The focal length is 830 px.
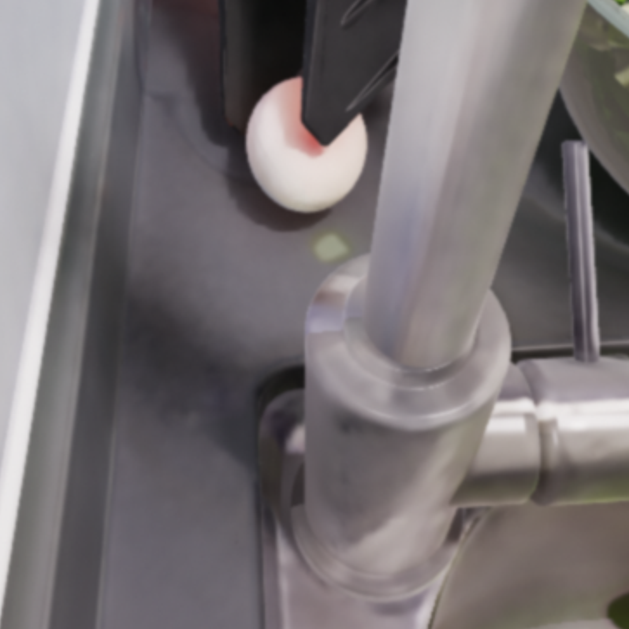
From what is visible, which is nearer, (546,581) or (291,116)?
(291,116)

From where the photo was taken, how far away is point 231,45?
0.960ft

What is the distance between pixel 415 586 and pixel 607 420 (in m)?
0.076

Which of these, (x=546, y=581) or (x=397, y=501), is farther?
(x=546, y=581)

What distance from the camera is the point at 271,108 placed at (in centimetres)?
27.3

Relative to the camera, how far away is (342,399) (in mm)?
172

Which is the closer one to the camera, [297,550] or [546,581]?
[297,550]

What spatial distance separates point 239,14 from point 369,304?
0.559ft

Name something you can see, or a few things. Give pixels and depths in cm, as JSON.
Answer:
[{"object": "steel tap spout", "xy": [395, 319], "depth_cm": 15.9}]

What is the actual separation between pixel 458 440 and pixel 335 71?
123 mm

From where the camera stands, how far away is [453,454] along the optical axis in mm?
186

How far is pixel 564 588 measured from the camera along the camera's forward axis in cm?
40.2

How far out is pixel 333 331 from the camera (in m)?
0.179

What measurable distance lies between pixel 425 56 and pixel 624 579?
35.5 cm

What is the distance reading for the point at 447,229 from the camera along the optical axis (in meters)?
0.133

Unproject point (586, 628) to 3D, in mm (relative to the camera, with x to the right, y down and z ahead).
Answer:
(125, 142, 409)

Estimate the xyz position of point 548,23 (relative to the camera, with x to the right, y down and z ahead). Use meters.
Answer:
(0.029, -0.036, 0.100)

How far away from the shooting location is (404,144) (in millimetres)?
124
